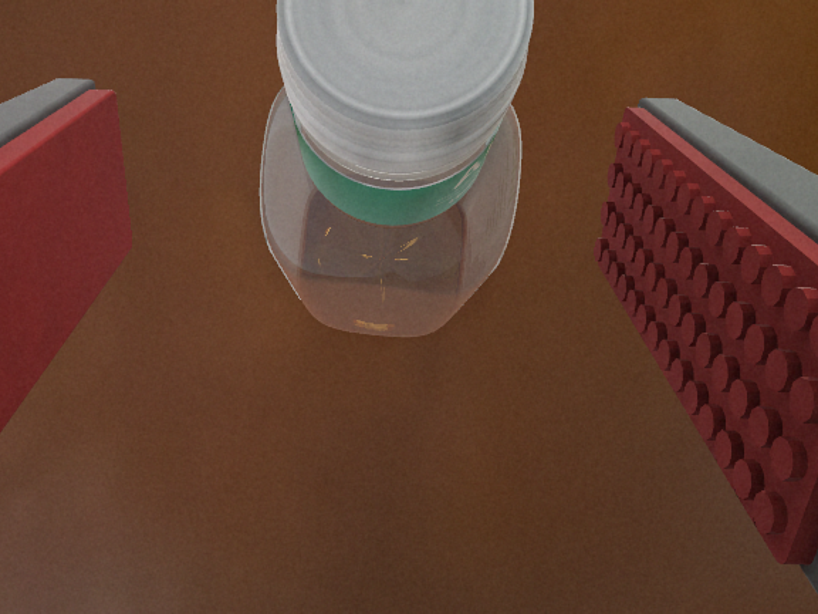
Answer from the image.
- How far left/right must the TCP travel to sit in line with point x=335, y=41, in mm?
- 4 millimeters left.
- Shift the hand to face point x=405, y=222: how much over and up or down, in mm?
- 8 millimeters right / 29 millimeters down.
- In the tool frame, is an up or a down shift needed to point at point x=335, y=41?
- Up.
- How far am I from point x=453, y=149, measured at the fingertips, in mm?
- 25 millimeters.
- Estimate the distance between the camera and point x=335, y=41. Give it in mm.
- 117 millimeters.
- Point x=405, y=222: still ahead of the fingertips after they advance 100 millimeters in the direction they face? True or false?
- False.
